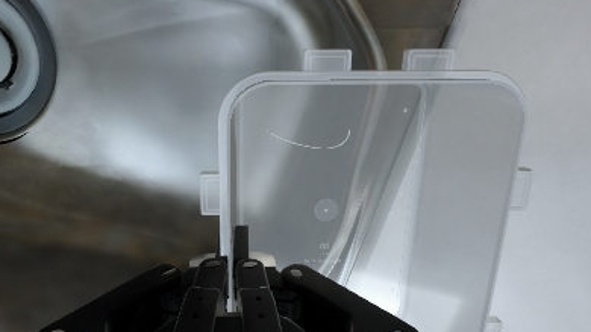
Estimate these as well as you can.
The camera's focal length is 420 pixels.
How far off is pixel (329, 29) from whoever took this picture?
=> about 426 mm
How much distance separates the camera from pixel (126, 94)?
=> about 452 mm
How much distance separates the camera from pixel (576, 108)?
=> about 311 mm
From the camera, how far is pixel (81, 302)?
=> about 388 mm
